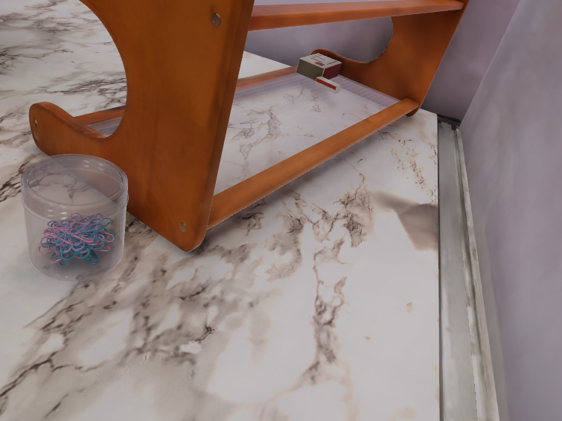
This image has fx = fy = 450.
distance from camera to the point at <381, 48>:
0.745 m
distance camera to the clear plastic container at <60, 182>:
0.251 m
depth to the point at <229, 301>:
0.288 m
